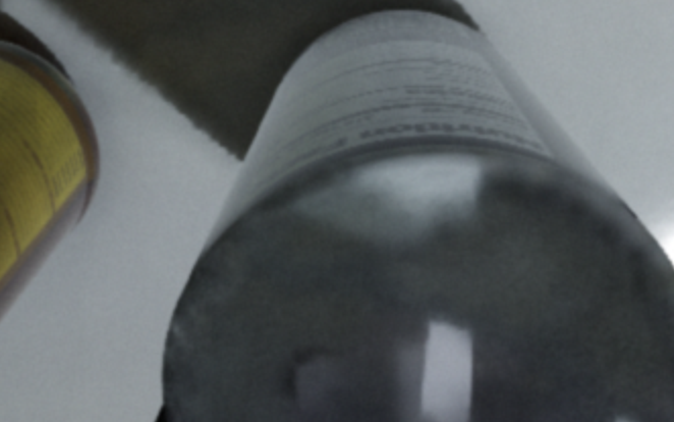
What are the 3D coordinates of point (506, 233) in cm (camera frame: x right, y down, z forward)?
(2.4, 0.3, 11.1)

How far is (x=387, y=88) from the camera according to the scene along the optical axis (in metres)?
0.142

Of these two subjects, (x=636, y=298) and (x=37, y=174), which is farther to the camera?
(x=37, y=174)

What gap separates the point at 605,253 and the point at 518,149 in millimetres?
20

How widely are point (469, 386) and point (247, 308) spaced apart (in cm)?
3.7

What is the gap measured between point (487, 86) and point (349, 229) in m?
0.054

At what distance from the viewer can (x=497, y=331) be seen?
0.117m

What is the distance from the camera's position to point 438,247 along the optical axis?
11.2 cm

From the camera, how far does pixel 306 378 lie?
0.121 meters

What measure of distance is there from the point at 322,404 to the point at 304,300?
0.019m

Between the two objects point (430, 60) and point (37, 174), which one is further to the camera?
point (37, 174)

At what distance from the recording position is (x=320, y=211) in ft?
0.363

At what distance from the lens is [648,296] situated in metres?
0.114

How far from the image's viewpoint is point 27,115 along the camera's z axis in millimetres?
215

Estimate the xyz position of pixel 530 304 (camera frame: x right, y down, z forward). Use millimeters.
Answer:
(29, 14, 115)

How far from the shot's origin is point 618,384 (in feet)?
0.393

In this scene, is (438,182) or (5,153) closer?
(438,182)

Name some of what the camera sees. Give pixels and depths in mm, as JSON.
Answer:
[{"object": "salt canister", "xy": [359, 300], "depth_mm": 116}]
